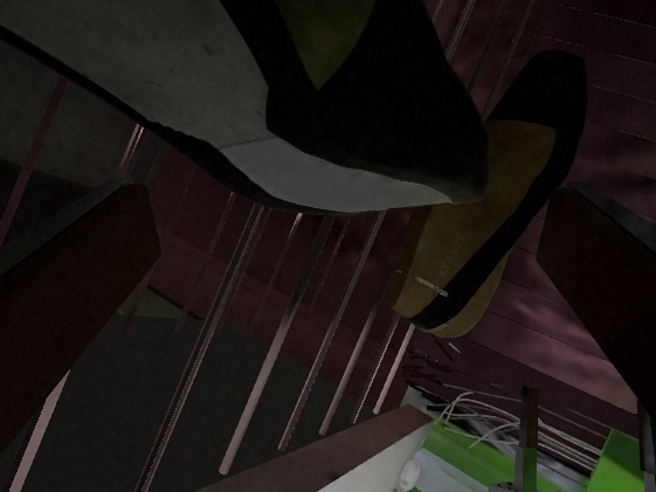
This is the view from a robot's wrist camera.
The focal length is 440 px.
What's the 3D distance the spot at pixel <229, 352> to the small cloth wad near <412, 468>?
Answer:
22.4 centimetres or so.
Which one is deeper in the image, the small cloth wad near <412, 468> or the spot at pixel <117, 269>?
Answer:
It's the small cloth wad near <412, 468>.
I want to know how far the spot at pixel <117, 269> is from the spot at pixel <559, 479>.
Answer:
Roughly 47.0 centimetres in a straight line.
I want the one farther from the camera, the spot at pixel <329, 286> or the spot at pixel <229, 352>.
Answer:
The more distant is the spot at pixel <329, 286>.
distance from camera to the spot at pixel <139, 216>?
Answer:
Around 8.0 centimetres.
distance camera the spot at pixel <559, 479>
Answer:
Roughly 40.5 centimetres.
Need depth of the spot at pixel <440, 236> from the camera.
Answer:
Roughly 34.4 centimetres.
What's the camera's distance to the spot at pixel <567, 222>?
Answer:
About 7.3 centimetres.
